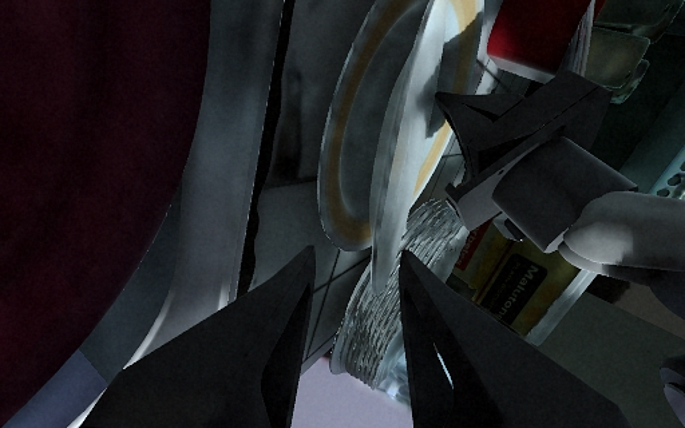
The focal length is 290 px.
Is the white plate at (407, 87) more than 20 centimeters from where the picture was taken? nope
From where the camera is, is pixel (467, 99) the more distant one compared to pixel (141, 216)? yep
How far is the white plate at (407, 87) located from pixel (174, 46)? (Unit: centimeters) 7.4
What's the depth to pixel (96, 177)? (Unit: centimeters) 9.7
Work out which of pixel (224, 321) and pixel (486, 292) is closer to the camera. pixel (224, 321)
